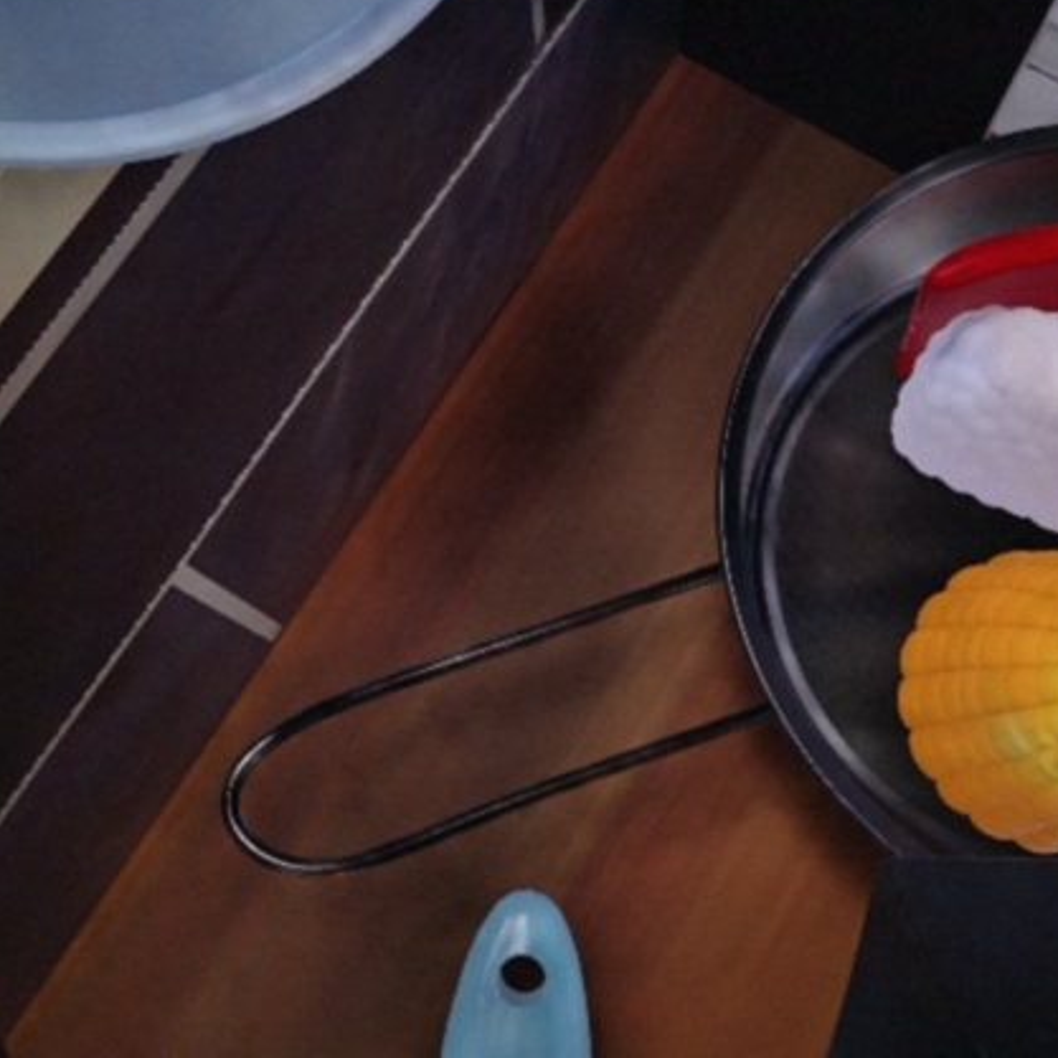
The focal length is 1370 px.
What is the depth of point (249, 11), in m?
0.07
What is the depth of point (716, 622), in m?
0.18
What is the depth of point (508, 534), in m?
0.18
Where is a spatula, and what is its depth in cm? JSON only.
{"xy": [539, 1028], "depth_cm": 15.5}
